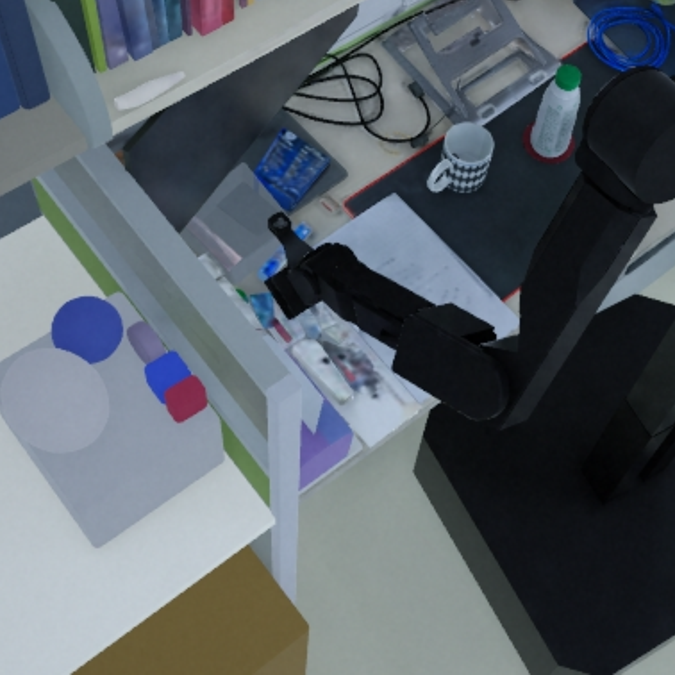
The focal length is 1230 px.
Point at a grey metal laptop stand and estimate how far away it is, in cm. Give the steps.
Location: (452, 66)
Opposite edges: (427, 94), (514, 16)
Apparent span = √((514 − 427)² + (94 − 16)²) = 117 px
Real span ≈ 20.9 cm
Distance = focal length × real span / apparent span = 1230 × 20.9 / 117 = 219.7 cm
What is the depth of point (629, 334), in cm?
249.4
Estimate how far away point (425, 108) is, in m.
2.074
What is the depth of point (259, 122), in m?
1.792
